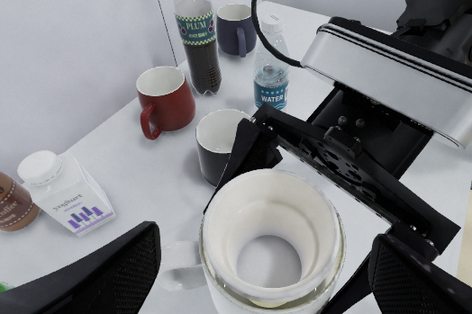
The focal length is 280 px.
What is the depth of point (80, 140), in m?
0.486
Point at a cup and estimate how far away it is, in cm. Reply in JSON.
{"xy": [299, 225], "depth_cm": 19.0}
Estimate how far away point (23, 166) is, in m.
0.300
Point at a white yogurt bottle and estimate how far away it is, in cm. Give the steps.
Pixel: (89, 209)
Edges: (31, 153), (96, 228)
Span in the image = sqrt((96 - 31)**2 + (228 - 153)**2) = 99 px
Physical span ~ 12.8 cm
Depth = focal length * physical span / span in the image = 280 * 12.8 / 99 = 36.2 cm
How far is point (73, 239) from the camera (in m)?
0.375
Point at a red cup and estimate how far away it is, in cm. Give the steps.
Pixel: (177, 100)
Edges: (151, 68), (174, 131)
Span in the image = sqrt((174 - 151)**2 + (131 - 68)**2) = 67 px
Physical span ~ 11.3 cm
Depth = focal length * physical span / span in the image = 280 * 11.3 / 67 = 47.2 cm
